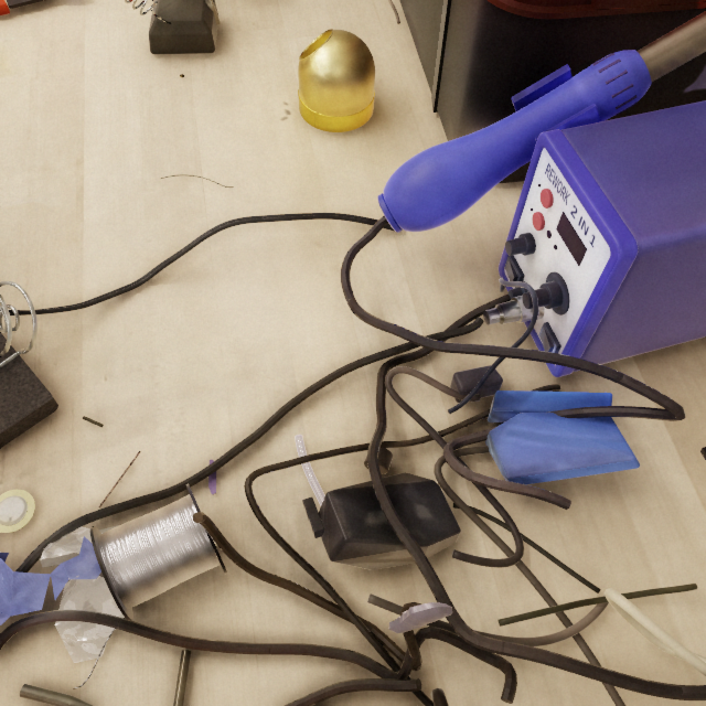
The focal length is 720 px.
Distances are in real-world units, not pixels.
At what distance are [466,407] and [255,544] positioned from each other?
16.0 cm

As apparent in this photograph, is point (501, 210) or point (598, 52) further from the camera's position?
point (501, 210)

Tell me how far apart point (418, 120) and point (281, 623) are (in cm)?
42.5

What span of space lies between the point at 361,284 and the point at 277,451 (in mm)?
143

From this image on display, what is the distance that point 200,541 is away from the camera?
0.37 meters

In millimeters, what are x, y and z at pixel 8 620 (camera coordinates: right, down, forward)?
(-188, 146, 393)

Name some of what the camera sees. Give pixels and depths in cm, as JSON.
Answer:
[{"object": "solder wire spool", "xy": [169, 537], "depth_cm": 37.2}, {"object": "blue hot air gun", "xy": [450, 179], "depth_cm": 46.0}, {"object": "blue angular block", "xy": [516, 450], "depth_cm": 42.4}]

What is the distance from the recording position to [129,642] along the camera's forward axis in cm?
38.9

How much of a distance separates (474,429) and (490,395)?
2.6cm

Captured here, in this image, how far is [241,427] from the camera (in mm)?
459

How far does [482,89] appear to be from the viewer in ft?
1.68

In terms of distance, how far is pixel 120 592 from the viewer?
1.195 feet

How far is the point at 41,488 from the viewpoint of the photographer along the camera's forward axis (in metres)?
0.43

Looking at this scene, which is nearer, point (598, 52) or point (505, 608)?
point (505, 608)

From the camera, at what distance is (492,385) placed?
0.46m

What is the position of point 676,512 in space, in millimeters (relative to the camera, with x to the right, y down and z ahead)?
(196, 96, 436)

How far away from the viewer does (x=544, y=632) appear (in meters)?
0.40
